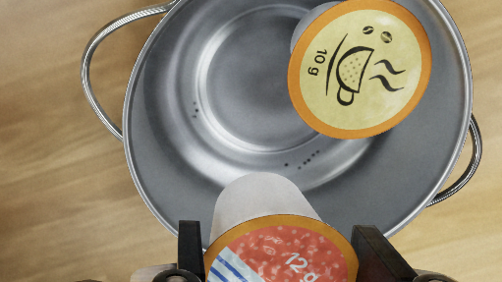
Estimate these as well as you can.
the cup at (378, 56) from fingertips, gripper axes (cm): 3.8 to the right / 5.9 up / 2.8 forward
